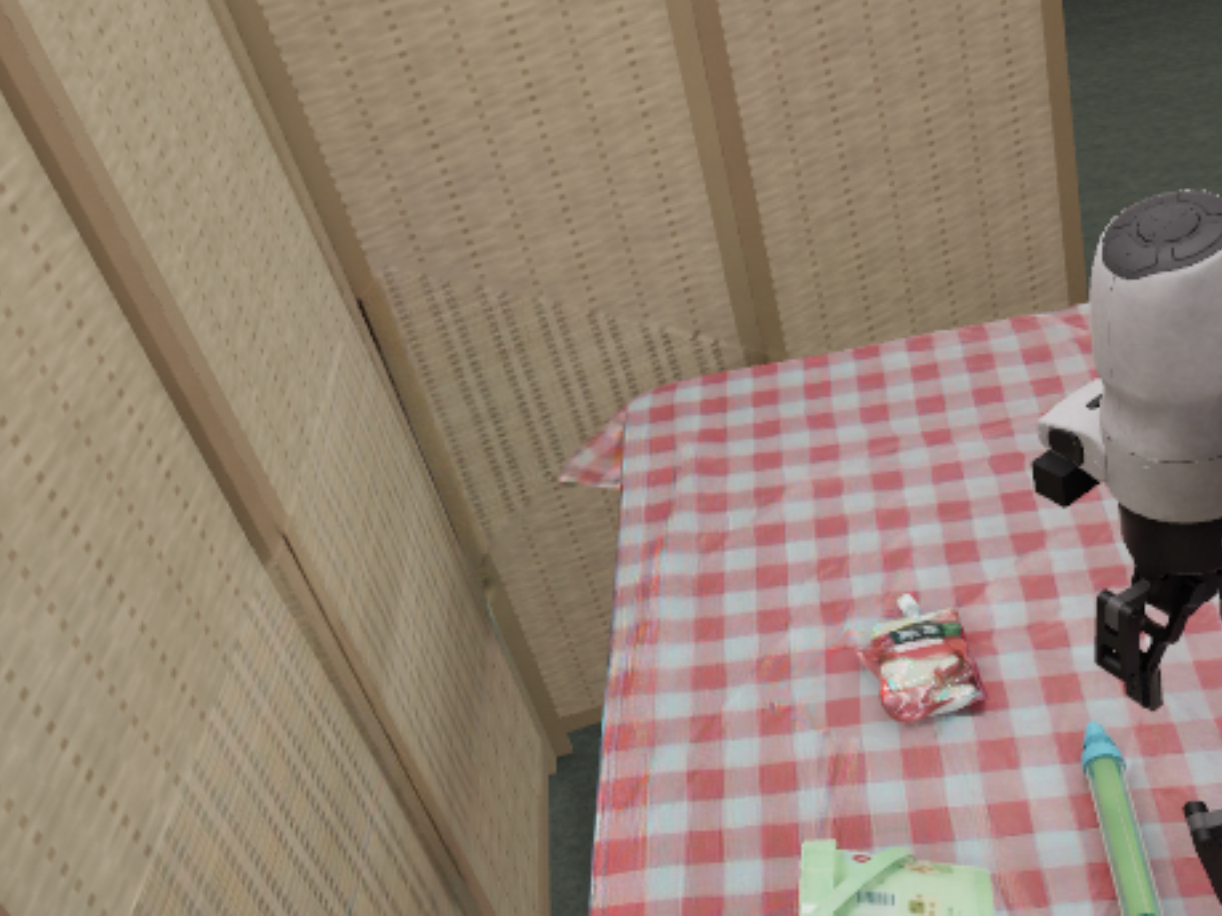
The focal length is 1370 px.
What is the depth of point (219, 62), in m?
1.445
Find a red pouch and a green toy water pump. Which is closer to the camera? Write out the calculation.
Red pouch: at (933, 680), depth: about 114.2 cm
Green toy water pump: at (1103, 789), depth: about 102.1 cm
Comparison: 102.1 < 114.2
Closer to the camera: green toy water pump
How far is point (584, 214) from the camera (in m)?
1.730
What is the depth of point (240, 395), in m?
1.263
